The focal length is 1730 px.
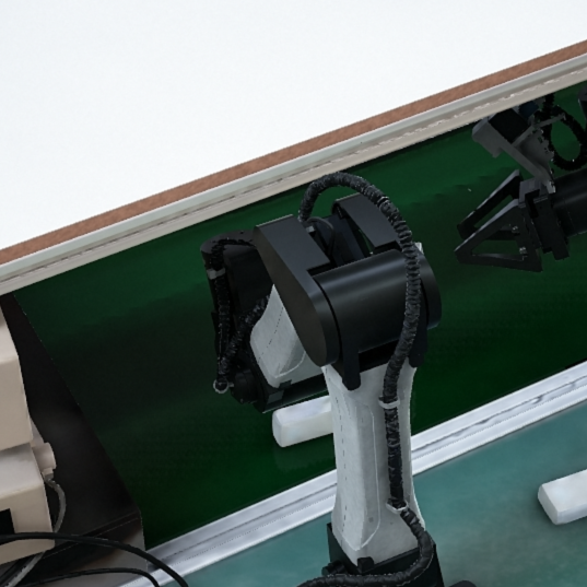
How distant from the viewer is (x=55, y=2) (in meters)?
1.418

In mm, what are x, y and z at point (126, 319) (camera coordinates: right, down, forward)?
(-168, 26, 1738)

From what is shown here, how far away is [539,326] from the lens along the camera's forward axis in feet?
5.668

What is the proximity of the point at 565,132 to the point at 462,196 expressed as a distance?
160 mm

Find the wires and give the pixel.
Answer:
(154, 562)

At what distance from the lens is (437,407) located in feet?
5.432

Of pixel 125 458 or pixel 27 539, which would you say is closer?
pixel 27 539

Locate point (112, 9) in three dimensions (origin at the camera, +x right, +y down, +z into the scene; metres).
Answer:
(-0.148, -0.232, 1.412)

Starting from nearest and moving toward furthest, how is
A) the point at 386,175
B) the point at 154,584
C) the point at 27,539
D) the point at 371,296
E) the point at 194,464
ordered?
the point at 371,296 < the point at 27,539 < the point at 154,584 < the point at 194,464 < the point at 386,175

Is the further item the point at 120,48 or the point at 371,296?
the point at 120,48

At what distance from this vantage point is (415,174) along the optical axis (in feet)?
6.185

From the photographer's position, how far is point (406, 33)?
138.7cm

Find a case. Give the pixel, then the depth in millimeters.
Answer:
[300, 425], 1605 millimeters

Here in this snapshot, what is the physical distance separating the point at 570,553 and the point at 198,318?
1.475 feet

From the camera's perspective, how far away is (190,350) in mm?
1709

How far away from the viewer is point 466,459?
1.606 metres

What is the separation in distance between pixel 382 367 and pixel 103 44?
14.40 inches

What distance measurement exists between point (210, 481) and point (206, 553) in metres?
0.085

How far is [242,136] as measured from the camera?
130.2 cm
